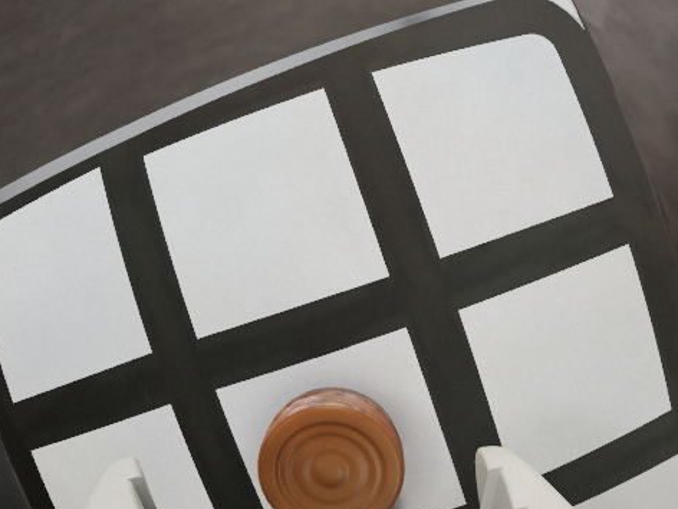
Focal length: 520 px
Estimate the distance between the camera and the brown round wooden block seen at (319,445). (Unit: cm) about 10.6 cm
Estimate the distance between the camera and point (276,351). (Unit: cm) about 12.6 cm
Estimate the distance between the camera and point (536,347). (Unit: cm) about 12.4 cm
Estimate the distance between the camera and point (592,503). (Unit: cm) about 12.1 cm
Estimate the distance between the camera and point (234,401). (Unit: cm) about 12.5 cm
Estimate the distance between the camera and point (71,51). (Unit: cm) about 13.2 cm
